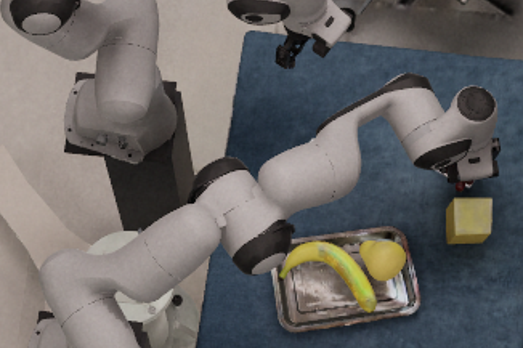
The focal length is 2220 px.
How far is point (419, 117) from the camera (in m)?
3.977
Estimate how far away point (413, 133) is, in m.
3.979
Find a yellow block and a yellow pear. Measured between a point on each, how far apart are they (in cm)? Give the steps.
Yellow block: at (464, 214), depth ≈ 423.5 cm
Yellow pear: at (376, 254), depth ≈ 421.7 cm
Difference in the image plane ≈ 18.6 cm
Depth difference = 423.5 − 421.7 = 1.8 cm
Straight-line distance = √(difference in the image plane² + depth difference²) = √(18.6² + 1.8²) = 18.7 cm
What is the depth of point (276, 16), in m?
3.922
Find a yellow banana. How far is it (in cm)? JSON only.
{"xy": [347, 270], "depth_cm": 424.9}
